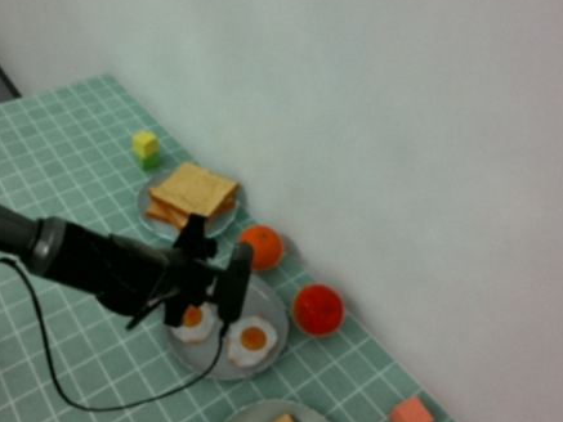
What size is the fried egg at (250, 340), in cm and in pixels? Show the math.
True size ≈ 6.9 cm
Opposite edges: (228, 340), (276, 340)
Apparent size = 276 − 228 = 48 px
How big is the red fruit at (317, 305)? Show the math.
True size ≈ 7.4 cm
Opposite edges: (317, 283), (317, 336)
Apparent size = 336 − 283 = 53 px
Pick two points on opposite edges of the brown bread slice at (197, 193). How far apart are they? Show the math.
True size ≈ 11.3 cm
Opposite edges: (164, 180), (222, 204)
Apparent size = √((222 − 164)² + (204 − 180)²) = 63 px
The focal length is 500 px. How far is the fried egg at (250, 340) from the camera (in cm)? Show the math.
Distance = focal length × true size / apparent size = 500 × 6.9 / 48 = 71.9 cm
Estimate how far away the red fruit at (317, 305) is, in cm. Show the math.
Distance = focal length × true size / apparent size = 500 × 7.4 / 53 = 69.8 cm
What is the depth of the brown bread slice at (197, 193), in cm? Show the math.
Distance = focal length × true size / apparent size = 500 × 11.3 / 63 = 89.7 cm
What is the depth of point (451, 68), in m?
0.484
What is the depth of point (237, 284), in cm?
57.6
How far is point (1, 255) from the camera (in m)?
0.817
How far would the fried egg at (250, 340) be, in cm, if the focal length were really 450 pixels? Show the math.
Distance = focal length × true size / apparent size = 450 × 6.9 / 48 = 64.7 cm
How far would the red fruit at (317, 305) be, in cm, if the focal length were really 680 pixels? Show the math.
Distance = focal length × true size / apparent size = 680 × 7.4 / 53 = 94.9 cm
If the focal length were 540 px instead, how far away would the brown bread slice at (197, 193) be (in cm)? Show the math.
Distance = focal length × true size / apparent size = 540 × 11.3 / 63 = 96.9 cm
